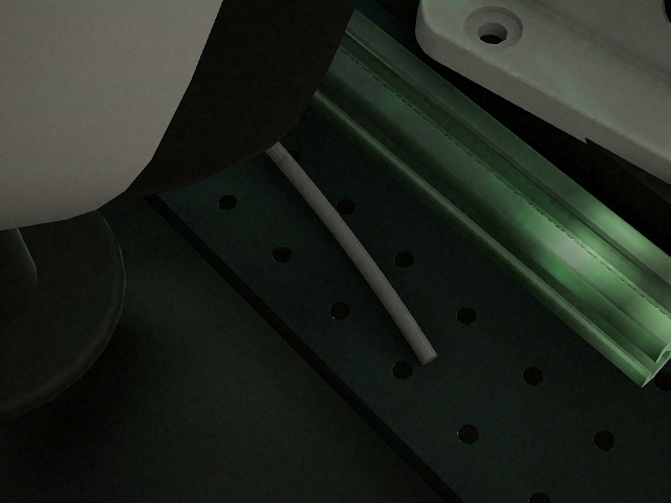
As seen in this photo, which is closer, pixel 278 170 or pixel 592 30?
pixel 592 30

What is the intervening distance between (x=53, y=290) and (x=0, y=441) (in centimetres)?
4.5

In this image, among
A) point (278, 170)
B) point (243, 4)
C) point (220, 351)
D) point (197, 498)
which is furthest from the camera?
point (278, 170)

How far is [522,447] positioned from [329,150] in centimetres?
11.1

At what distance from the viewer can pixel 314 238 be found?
0.317 m

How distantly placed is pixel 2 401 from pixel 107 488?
0.124 ft

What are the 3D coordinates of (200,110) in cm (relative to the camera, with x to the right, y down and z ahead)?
(-2.1, -2.2, 17.0)

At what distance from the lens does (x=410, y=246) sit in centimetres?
31.5

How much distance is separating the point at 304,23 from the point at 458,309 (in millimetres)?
145

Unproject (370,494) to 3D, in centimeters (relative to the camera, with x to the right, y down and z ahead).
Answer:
(0.9, 6.5, 28.6)

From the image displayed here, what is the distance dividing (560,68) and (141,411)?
15.1 cm

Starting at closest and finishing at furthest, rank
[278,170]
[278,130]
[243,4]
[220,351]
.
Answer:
[243,4]
[278,130]
[220,351]
[278,170]

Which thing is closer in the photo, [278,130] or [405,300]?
[278,130]

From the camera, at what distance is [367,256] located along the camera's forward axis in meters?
0.299

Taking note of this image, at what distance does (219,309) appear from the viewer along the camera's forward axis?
1.039 ft

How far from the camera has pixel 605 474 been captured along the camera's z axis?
27.8 centimetres

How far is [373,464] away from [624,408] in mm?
69

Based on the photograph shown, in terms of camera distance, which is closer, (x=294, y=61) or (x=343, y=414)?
(x=294, y=61)

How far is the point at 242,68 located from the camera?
0.170m

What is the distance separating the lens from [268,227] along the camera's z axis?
1.047 feet

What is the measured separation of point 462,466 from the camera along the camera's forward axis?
0.915 feet

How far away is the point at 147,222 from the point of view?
334 millimetres

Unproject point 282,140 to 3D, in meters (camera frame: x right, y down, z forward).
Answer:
(-0.017, -0.035, 0.337)
